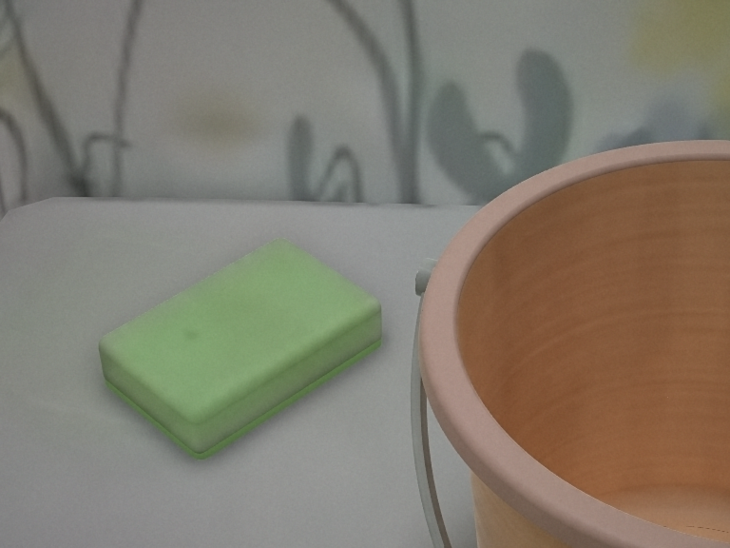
How far away does the green sponge seen at (237, 352) sit from the point where this was shot? Answer in inches. Number only. 25.2
Distance of the point at (107, 308) from the lens? Answer in inches. Number only. 27.8
The point at (91, 250) is how far from the green sponge seen at (237, 352)? Answer in inches. Number only. 5.3
For the point at (230, 362) and the point at (146, 208), which is farther from the camera? point at (146, 208)
checking depth order, the point at (91, 250) or the point at (590, 242) nearer the camera? point at (590, 242)
How far is the point at (180, 267) away from the point at (107, 308)? Answer in inches. Number only. 1.7
Can you estimate how far the point at (230, 362) is from the point at (590, 242)? Answer in inches. Number only. 7.2
distance from camera to the point at (564, 183)? Answer in inches. Number only. 19.7
